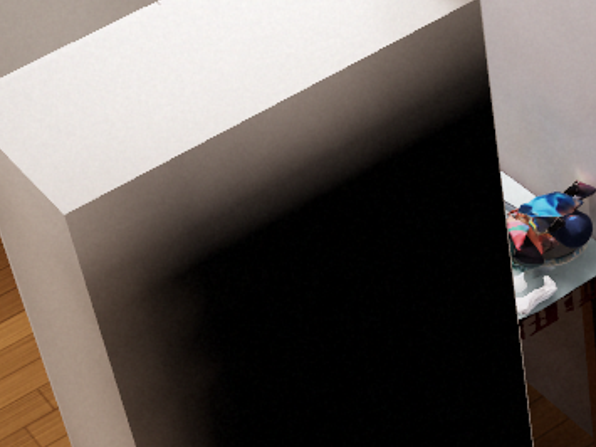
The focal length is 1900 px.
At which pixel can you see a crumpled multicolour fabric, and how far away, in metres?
(534, 214), 4.337 metres

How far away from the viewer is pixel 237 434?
334.7 cm

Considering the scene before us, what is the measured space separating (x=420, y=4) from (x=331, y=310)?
56.1cm

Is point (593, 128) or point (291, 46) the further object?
point (593, 128)

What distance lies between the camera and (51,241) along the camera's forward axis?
3.043 meters

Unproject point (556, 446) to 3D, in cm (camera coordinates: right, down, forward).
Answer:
(67.6, 58.1, 497.3)

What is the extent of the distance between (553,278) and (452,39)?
1322mm

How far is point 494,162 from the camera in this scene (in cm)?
337.6

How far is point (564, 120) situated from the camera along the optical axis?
4299 millimetres

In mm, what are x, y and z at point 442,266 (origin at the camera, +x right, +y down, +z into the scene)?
(261, 77, 3434)

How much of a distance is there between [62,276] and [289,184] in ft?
1.310

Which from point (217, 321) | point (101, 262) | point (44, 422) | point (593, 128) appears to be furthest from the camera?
point (44, 422)

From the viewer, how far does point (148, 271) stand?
3.041m

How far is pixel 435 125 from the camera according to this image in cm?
324.6

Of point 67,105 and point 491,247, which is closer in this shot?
point 67,105

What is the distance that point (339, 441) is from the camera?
351.2 cm

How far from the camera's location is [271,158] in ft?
10.074

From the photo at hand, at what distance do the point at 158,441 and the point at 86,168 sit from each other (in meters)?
0.541
